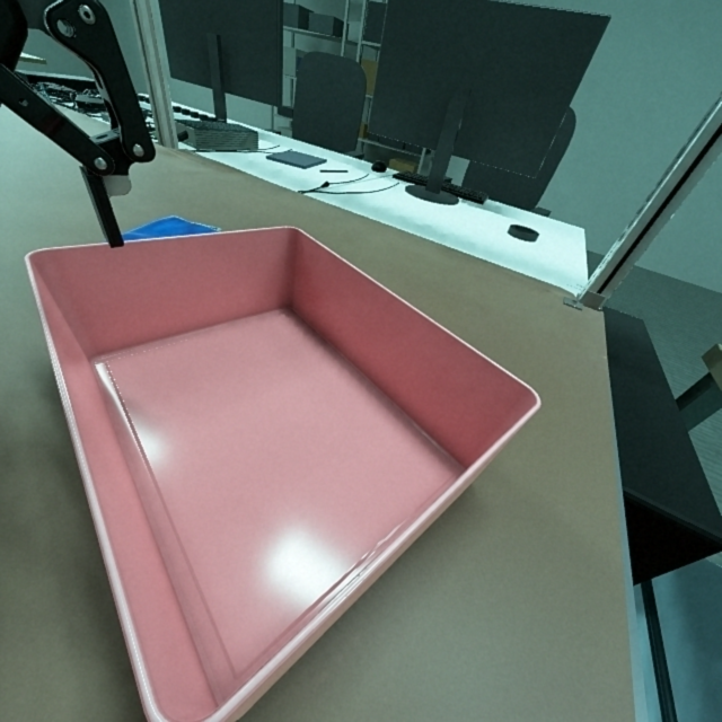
closest between the pink box seen at (271, 510) and the spot at pixel (158, 231): the pink box seen at (271, 510)
spatial distance the spot at pixel (362, 337) to the pink box seen at (271, 510): 18.3 cm
the spot at pixel (362, 337) observed depth: 33.5 cm
farther from viewpoint the spot at pixel (419, 431) vs the spot at pixel (390, 721): the spot at pixel (419, 431)
estimated 3D distance, the spot at pixel (270, 63) to the spot at pixel (158, 231): 110.8 cm
the spot at pixel (270, 63) depth estimate: 117.1 cm
distance from camera to the spot at pixel (451, 684): 17.9 cm
distance between the spot at pixel (53, 352) and the spot at pixel (451, 684): 28.5 cm
